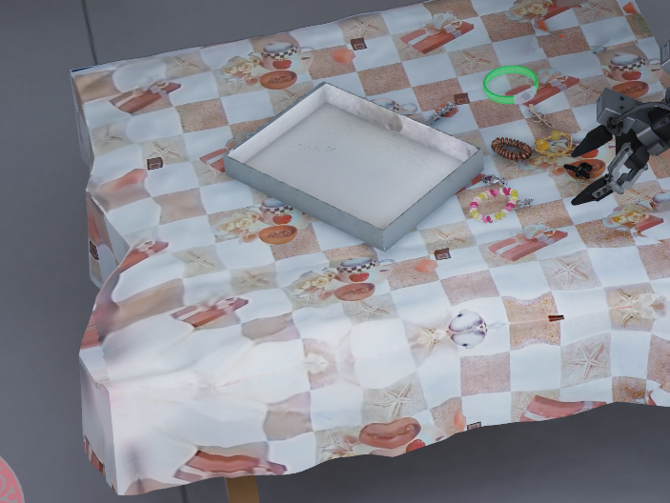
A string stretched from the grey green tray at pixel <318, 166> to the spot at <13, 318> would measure 83 centimeters.
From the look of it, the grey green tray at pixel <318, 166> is 452 centimeters from the camera.
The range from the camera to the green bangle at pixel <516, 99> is 458 centimeters.
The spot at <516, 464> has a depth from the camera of 476 centimeters.
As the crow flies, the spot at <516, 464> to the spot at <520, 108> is 55 centimeters.
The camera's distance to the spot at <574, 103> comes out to 457 centimeters.
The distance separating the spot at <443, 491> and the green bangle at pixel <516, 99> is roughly 60 centimeters.
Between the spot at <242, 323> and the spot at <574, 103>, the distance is 64 centimeters.
